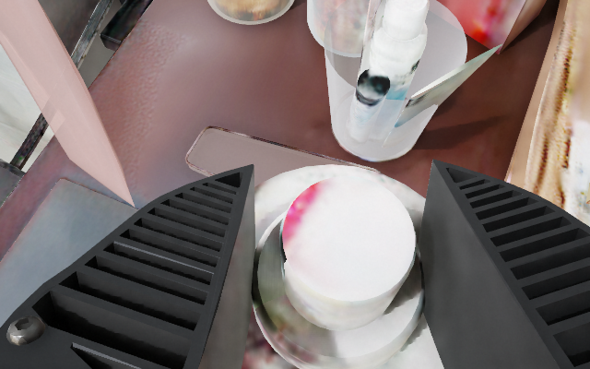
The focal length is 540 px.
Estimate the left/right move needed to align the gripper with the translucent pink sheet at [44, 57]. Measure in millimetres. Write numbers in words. left: one hundred eight millimetres
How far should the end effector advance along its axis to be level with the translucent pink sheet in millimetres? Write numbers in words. one hundred twenty-seven millimetres
